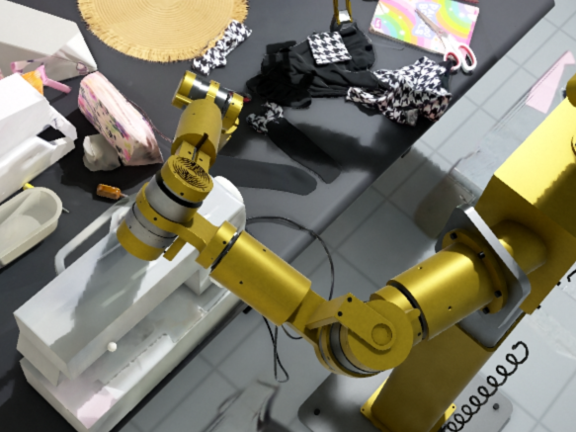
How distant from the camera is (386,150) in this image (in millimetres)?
1989

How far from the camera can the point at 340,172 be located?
1943 millimetres

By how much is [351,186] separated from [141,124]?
0.453 metres

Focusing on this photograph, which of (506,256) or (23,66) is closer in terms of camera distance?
(506,256)

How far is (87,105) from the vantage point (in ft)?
6.193

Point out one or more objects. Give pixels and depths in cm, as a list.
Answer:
- round straw placemat (166, 13): 210.2 cm
- houndstooth fabric square (332, 43): 210.2 cm
- houndstooth headband (239, 31): 209.7 cm
- crumpled houndstooth garment (413, 88): 203.7 cm
- pink floral pouch (113, 128): 183.5 cm

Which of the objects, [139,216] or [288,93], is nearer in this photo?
[139,216]

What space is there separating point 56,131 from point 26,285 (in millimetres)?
347

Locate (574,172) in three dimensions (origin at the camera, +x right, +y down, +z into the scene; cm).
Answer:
(42.6, -6.5, 134.6)

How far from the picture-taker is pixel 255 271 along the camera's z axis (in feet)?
4.248

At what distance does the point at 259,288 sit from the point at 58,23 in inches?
38.53

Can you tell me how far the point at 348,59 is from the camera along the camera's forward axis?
2.074 m

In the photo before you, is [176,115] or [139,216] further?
[176,115]

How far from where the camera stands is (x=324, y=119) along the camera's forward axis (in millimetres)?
2012

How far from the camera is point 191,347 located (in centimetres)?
170.7

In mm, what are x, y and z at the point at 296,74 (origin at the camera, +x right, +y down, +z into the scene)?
(20, -317, 2059)

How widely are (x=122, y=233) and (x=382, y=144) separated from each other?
82.5 cm

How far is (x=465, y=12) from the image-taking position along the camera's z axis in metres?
2.194
